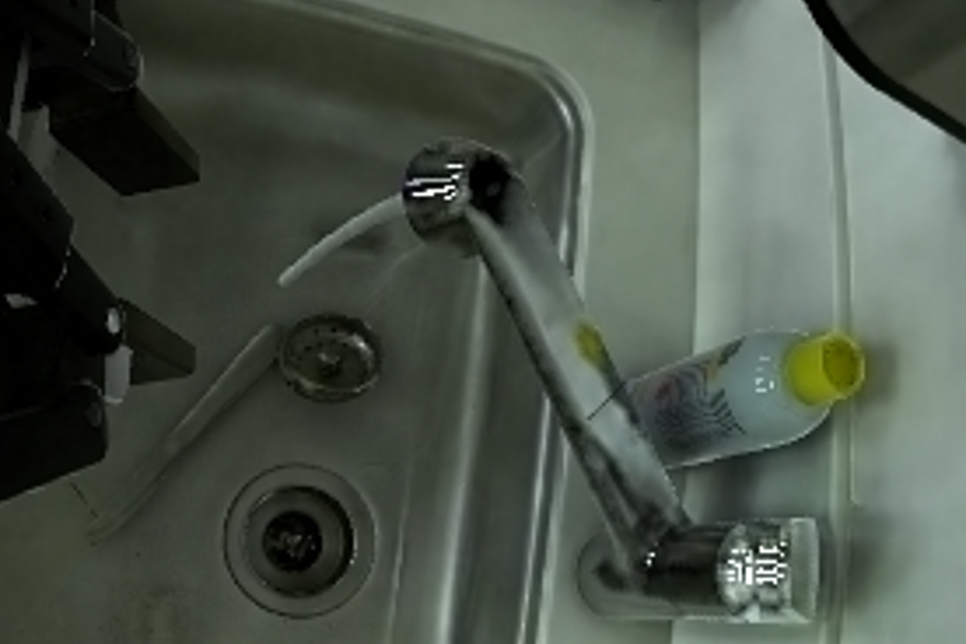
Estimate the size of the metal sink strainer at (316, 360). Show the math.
True size ≈ 7.9 cm
Endpoints: (276, 360), (380, 360)
Size in the image = 380 − 276 = 104 px
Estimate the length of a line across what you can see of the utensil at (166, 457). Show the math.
True size ≈ 21.9 cm
Endpoints: (91, 544), (282, 325)
Size in the image = √((282 − 91)² + (544 − 325)²) = 291 px
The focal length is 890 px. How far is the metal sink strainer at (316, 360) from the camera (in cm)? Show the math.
Distance from the camera = focal length × true size / size in the image = 890 × 7.9 / 104 = 67.6 cm
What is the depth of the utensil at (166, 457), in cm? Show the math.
Distance from the camera = focal length × true size / size in the image = 890 × 21.9 / 291 = 67.0 cm
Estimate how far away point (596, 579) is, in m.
0.527
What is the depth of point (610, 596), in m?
0.516
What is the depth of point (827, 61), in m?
0.513
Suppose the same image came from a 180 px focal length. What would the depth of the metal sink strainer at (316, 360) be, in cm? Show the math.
Distance from the camera = focal length × true size / size in the image = 180 × 7.9 / 104 = 13.7 cm
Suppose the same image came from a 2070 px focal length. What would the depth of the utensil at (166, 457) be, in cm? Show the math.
Distance from the camera = focal length × true size / size in the image = 2070 × 21.9 / 291 = 155.8 cm
